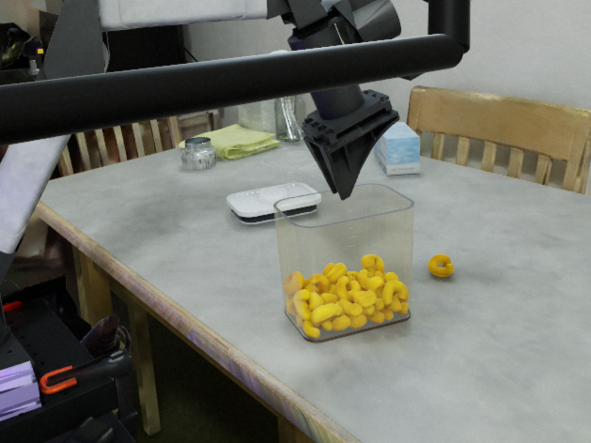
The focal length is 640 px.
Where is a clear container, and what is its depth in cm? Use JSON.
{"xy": [327, 294], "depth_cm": 74.1}
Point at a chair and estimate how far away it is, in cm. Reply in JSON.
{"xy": [536, 124], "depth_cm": 125.6}
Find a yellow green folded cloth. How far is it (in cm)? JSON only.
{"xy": [233, 146], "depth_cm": 151.7}
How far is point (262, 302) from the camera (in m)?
0.860
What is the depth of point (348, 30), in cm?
71.9
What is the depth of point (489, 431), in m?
0.600
